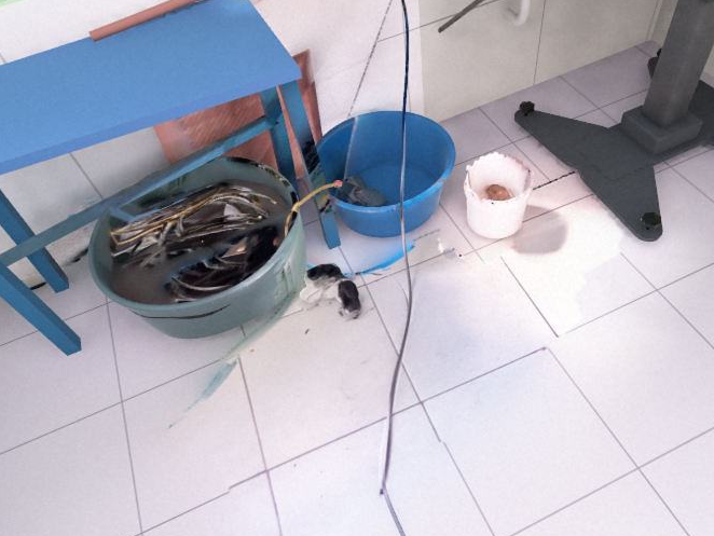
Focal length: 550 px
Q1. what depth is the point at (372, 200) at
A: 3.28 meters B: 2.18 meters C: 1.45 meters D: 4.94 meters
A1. B: 2.18 meters

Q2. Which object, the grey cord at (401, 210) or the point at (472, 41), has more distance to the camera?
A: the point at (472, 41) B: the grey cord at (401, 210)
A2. A: the point at (472, 41)

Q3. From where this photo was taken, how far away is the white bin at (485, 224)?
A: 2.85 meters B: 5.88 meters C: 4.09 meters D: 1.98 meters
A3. D: 1.98 meters

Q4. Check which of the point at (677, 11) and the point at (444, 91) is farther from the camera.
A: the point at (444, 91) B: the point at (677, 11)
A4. A: the point at (444, 91)

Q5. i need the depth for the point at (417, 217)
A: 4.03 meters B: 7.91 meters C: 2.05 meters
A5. C: 2.05 meters

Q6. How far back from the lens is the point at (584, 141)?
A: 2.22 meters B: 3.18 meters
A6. A: 2.22 meters

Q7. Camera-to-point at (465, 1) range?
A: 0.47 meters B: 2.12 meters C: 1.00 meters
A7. B: 2.12 meters

